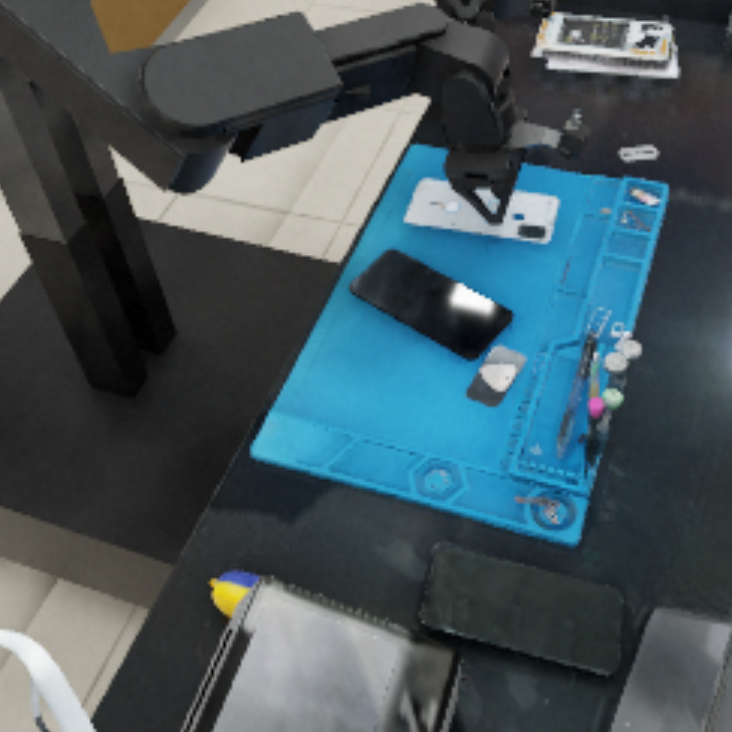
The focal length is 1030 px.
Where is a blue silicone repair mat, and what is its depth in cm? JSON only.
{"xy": [390, 375], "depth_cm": 99.1}
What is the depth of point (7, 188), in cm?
134.9
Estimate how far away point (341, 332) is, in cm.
103.2
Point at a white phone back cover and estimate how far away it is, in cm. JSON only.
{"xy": [546, 206], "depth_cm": 113.4}
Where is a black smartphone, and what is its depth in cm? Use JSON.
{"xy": [546, 625], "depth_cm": 80.3}
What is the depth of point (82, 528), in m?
1.488
